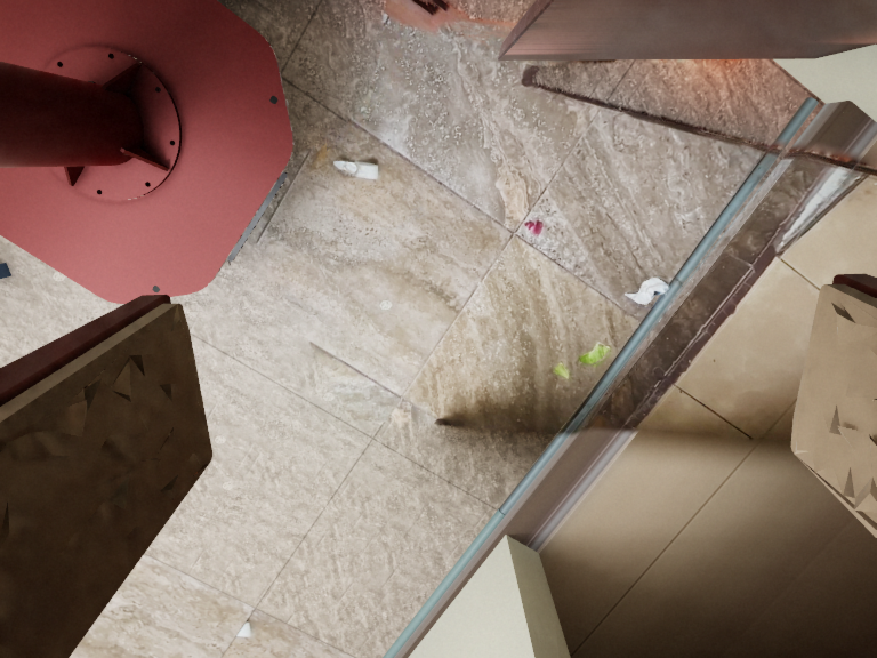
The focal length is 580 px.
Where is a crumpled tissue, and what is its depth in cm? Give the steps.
Location: (654, 286)
Opposite edges: (635, 300), (662, 280)
Apparent size = sqrt((662 - 635)**2 + (300 - 280)**2) = 34 px
True size ~ 7.4 cm
Distance = focal length * true size / apparent size = 580 * 7.4 / 34 = 126.2 cm
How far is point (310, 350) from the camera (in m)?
1.380
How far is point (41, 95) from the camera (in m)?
0.739
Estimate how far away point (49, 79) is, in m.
0.782
